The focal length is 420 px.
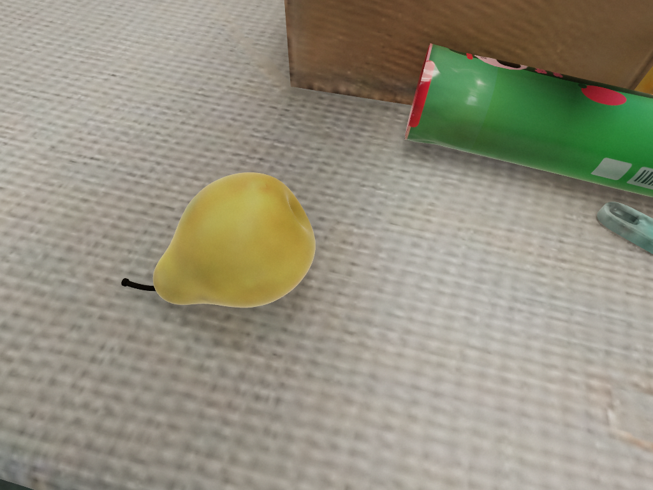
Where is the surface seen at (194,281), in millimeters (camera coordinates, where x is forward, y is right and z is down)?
(214, -68, 18)

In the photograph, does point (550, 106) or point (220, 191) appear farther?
point (550, 106)

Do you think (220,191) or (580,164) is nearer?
(220,191)

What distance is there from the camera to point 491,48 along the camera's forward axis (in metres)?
0.328

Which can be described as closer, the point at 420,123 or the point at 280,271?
the point at 280,271

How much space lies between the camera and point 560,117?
0.939ft

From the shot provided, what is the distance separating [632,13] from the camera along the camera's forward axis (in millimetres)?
293

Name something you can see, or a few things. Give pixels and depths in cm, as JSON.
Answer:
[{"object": "small teal brush", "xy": [635, 227], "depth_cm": 29.8}, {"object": "green can", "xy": [584, 148], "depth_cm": 29.1}, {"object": "yellow pear", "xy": [259, 226], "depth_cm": 20.1}]

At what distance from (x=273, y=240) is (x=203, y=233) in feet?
0.111

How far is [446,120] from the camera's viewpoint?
0.990ft

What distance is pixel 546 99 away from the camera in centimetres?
28.7

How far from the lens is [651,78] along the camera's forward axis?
1.215 feet

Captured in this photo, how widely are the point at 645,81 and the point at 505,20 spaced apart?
0.547 ft

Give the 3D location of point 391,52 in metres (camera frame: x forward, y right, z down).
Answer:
(0.343, 0.053, -0.158)

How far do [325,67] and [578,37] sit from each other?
7.67 inches

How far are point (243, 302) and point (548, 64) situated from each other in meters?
0.300

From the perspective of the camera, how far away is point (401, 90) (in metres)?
0.369

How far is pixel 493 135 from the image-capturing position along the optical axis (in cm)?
30.1
